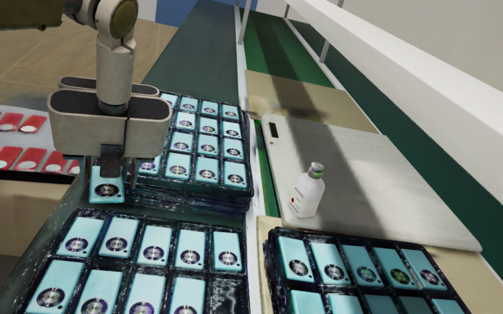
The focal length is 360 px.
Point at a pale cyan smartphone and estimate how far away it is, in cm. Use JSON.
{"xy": [179, 166], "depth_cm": 86.5}
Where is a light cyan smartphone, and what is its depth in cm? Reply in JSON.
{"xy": [59, 288], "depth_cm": 59.0}
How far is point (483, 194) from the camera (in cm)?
131.2
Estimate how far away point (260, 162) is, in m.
1.141
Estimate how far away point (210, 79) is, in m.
1.733
